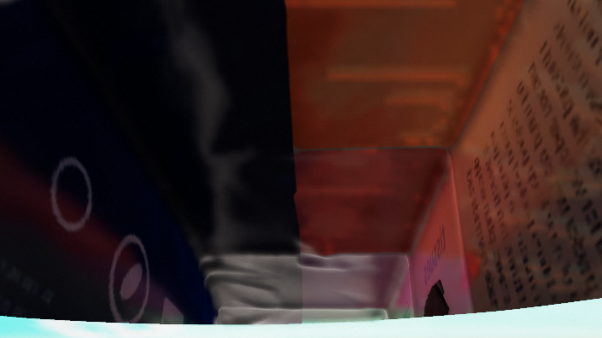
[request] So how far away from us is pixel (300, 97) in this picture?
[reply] Approx. 8.5 centimetres
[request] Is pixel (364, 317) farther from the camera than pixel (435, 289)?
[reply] Yep
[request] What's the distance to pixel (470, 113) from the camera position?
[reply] Approx. 8.6 centimetres
